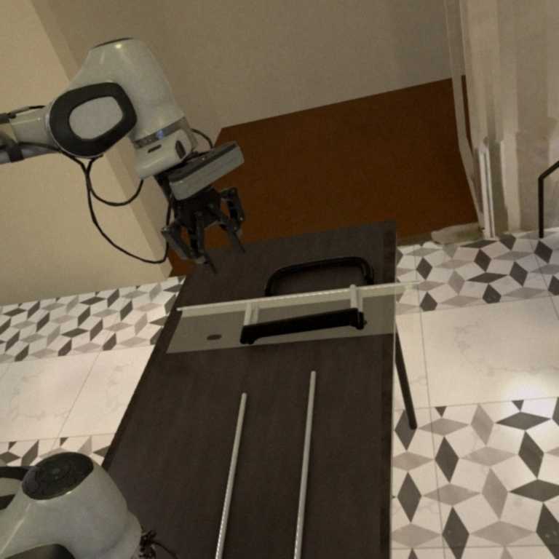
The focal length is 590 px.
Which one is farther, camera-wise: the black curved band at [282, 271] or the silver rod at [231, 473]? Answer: The black curved band is the more distant one.
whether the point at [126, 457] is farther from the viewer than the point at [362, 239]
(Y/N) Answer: N
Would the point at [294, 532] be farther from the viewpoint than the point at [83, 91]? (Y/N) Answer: Y
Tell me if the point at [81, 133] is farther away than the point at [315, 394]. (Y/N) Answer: N
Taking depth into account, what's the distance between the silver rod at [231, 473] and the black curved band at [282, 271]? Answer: Somewhere around 58.0 cm.
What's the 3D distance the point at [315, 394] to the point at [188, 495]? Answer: It's about 30.9 cm.
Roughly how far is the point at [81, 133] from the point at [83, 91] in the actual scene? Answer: I'd say 5.5 cm.
